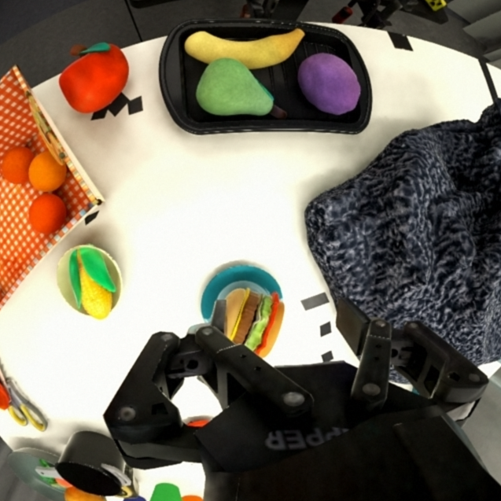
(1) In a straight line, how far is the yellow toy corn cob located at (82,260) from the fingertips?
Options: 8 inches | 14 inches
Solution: 8 inches
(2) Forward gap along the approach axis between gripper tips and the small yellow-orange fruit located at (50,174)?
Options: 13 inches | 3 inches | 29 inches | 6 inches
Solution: 3 inches
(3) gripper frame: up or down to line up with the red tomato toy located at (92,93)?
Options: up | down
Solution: up
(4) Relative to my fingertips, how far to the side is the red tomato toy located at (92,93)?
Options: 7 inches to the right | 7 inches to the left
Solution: 7 inches to the left
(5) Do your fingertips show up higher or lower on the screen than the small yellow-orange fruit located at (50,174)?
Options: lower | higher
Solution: lower
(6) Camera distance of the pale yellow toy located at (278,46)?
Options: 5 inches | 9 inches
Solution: 9 inches
